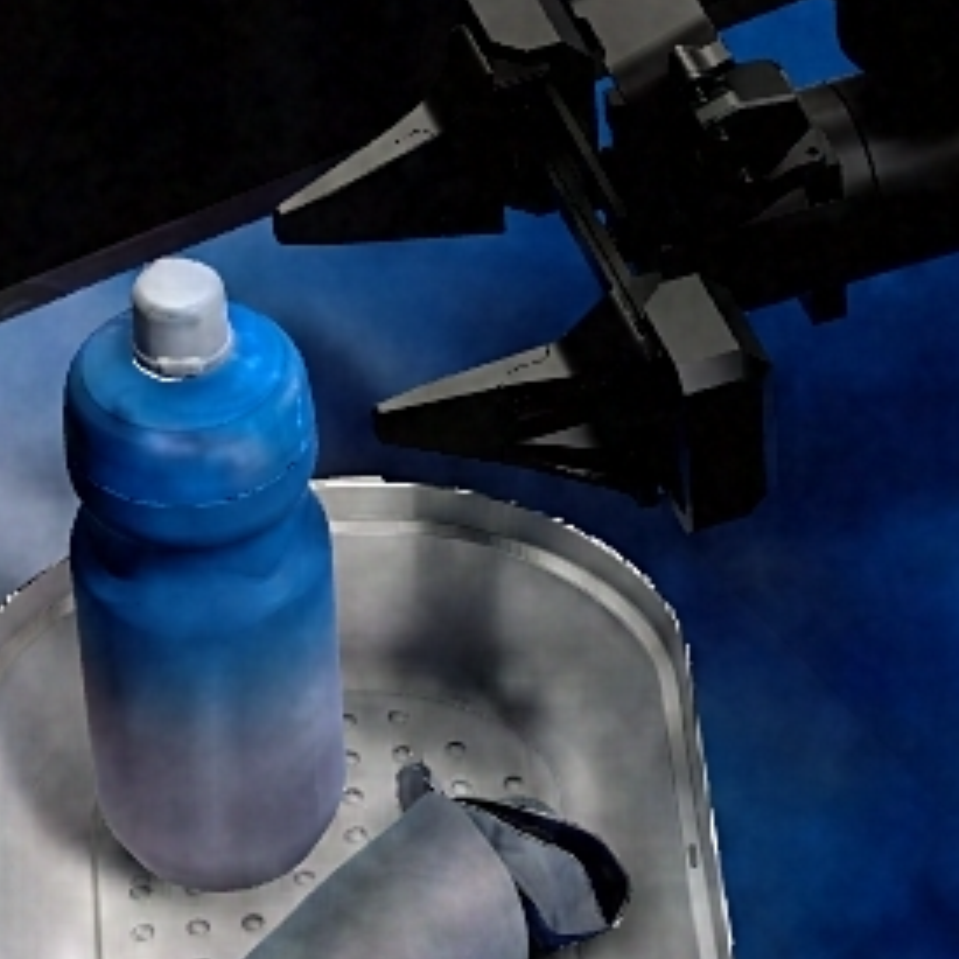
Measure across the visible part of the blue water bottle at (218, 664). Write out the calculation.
True size ~ 7.3 cm
Edge pixels: (84, 679), (339, 651)
Size in the image = sqrt((339 - 84)**2 + (679 - 651)**2) = 257 px
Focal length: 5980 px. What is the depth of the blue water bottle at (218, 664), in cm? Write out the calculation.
Distance from the camera = focal length * true size / size in the image = 5980 * 7.3 / 257 = 169.9 cm
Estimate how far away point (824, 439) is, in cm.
190.9
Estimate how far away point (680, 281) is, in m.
1.620
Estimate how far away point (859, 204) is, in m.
1.668
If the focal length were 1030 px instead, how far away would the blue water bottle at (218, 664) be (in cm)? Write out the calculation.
Distance from the camera = focal length * true size / size in the image = 1030 * 7.3 / 257 = 29.3 cm
